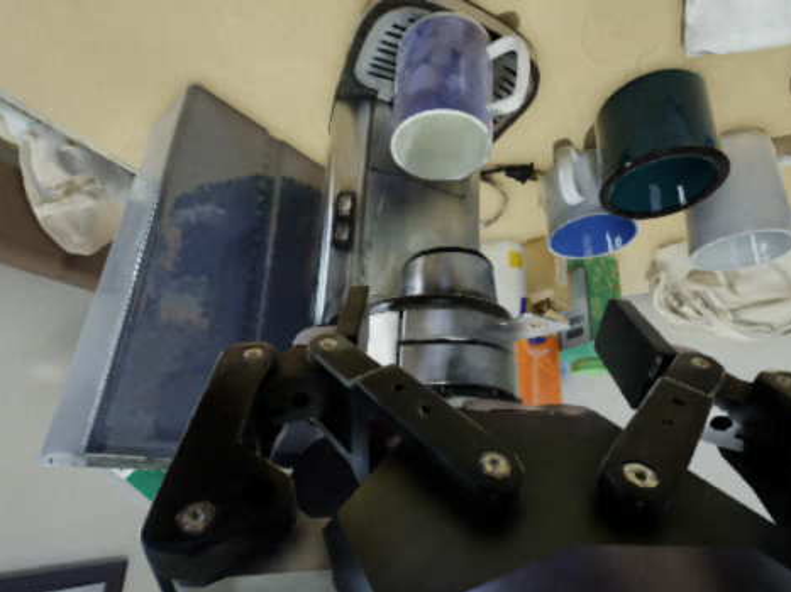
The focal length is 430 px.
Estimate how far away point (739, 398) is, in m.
0.112
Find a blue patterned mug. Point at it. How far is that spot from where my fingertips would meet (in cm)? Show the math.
Where the fingertips would meet: pixel (481, 299), depth ≈ 17.1 cm
Blue patterned mug: pixel (453, 53), depth ≈ 30.9 cm
Forward = object depth - fingertip depth = 30.9 - 17.1 = 13.8 cm
Right of the fingertips ≈ 0.4 cm
Down from the fingertips ≈ -18.9 cm
Straight-line distance = √(forward² + right² + down²) = √(13.8² + 0.4² + (-18.9)²) = 23.4 cm
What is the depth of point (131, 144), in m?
0.505
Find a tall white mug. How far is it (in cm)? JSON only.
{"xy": [746, 220], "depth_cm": 40.8}
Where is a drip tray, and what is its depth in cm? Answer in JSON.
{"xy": [365, 68], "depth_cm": 37.2}
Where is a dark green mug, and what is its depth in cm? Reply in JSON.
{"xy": [652, 158], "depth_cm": 36.2}
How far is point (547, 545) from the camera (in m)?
0.070
